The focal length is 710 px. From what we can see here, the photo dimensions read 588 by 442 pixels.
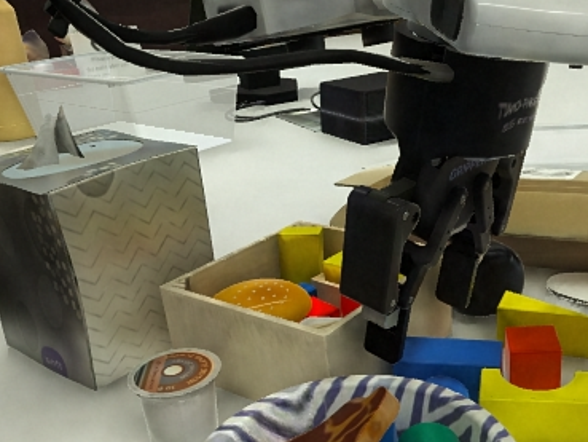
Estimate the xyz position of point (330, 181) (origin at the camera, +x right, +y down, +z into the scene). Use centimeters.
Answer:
(4.5, -4.5, 83.7)

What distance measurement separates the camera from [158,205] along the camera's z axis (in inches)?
18.72

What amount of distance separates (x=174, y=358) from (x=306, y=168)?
1.729 feet

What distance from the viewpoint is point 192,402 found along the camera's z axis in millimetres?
372

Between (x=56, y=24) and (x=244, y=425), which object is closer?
(x=56, y=24)

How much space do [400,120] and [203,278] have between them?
193 mm

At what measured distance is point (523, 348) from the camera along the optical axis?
0.391 m

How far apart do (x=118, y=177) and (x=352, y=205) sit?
184 millimetres

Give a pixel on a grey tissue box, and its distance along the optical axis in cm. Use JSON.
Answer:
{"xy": [80, 289], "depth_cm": 44.0}

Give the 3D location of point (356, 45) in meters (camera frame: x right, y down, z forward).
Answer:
(0.177, -0.478, 2.000)

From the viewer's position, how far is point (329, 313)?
455mm

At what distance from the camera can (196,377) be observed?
1.231 ft

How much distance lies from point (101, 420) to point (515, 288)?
28.3 centimetres

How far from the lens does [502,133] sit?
1.059 ft

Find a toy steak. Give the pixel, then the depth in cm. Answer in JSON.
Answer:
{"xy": [349, 439], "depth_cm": 30.2}

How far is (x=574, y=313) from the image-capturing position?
0.422m

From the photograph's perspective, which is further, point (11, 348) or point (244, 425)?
point (11, 348)

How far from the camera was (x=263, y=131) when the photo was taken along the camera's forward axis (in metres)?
1.109

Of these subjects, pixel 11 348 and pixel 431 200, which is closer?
pixel 431 200
